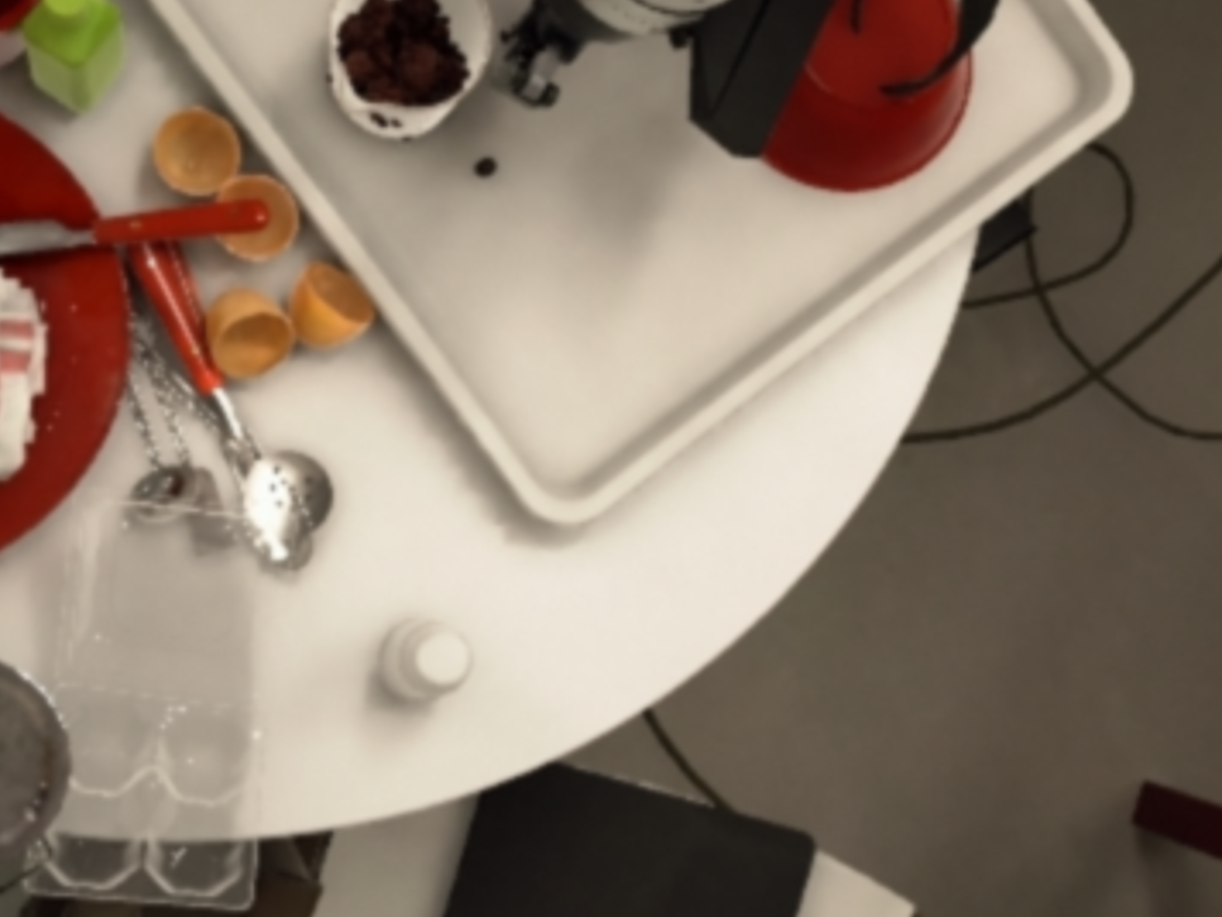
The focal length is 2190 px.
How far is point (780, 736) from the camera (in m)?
1.99
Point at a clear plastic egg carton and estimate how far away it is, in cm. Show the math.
Position in the image: (142, 592)
Edges: (137, 899), (186, 498)
Span in the image = √((186 − 137)² + (899 − 498)²) = 404 px
Actual span ≈ 20.0 cm
Distance from the camera = focal length × actual span / span in the image = 2190 × 20.0 / 404 = 108.4 cm
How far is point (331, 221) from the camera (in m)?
1.16
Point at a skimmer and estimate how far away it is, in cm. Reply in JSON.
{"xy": [255, 482], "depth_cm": 116.0}
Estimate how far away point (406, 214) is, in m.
1.20
